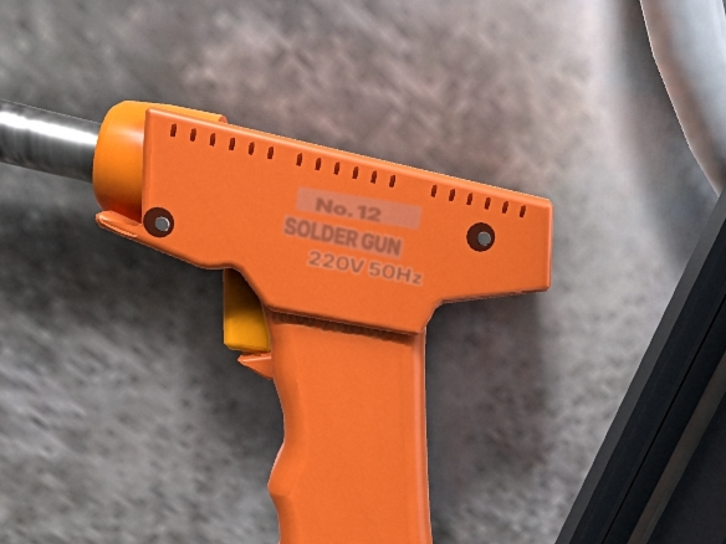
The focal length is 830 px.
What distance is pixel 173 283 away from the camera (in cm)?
23.1

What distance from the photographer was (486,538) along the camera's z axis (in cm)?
24.8

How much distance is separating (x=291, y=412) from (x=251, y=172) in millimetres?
56

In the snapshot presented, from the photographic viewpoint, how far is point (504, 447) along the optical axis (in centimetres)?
24.0

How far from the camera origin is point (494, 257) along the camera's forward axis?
190 millimetres

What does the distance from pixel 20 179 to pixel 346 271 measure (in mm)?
92

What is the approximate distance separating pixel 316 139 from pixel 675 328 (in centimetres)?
10.1

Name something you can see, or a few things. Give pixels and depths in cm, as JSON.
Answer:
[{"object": "white hose coil", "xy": [706, 9], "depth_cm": 18.0}]

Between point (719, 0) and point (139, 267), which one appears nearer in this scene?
point (719, 0)

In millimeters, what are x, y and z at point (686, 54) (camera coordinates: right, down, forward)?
(71, -47, 183)

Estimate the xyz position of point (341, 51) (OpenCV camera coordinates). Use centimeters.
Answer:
(-0.4, -5.3, 21.4)

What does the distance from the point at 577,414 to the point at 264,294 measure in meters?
0.102

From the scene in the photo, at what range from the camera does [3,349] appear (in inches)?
9.37

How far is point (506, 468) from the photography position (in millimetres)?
242

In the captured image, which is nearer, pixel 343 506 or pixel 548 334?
pixel 343 506

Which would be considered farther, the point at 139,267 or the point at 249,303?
the point at 139,267

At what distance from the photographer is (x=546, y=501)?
0.244 m

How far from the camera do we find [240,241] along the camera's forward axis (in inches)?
7.49
